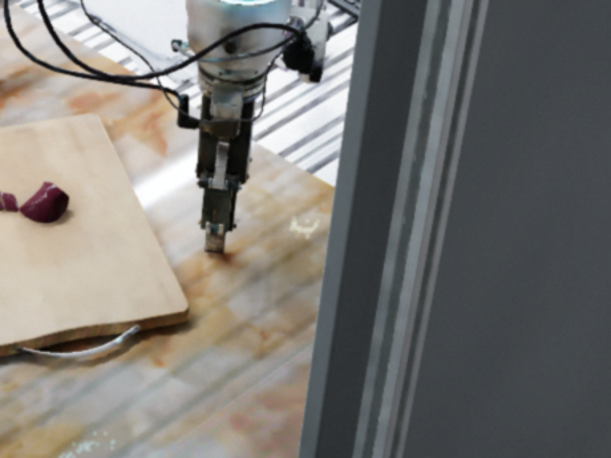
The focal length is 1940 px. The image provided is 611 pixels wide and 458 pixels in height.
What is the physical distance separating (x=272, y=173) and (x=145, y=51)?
25.8cm

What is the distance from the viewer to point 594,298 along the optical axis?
6.213 feet

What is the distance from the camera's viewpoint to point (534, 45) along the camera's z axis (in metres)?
1.499

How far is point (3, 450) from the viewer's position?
1.768 metres

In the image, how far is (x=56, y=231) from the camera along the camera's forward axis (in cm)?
198.5

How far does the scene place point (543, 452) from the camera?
2007 mm

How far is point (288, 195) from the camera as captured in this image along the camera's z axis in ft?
6.863

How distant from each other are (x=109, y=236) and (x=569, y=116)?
56.7cm

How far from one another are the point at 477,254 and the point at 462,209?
7.9 cm

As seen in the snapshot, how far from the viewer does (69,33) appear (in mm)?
2289

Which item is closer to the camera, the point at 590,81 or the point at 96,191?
the point at 590,81

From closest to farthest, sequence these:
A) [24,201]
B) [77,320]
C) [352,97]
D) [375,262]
[352,97]
[375,262]
[77,320]
[24,201]

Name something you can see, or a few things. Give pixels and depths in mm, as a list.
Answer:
- wooden cutting board (19, 291): 1910 mm

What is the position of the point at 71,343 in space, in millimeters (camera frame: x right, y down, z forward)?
(-228, 111, 1884)

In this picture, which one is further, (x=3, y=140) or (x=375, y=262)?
(x=3, y=140)

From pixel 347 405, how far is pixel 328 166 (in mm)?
618

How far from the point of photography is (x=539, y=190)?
5.417 feet

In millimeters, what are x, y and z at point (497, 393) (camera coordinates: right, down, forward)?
(180, 154, 1814)
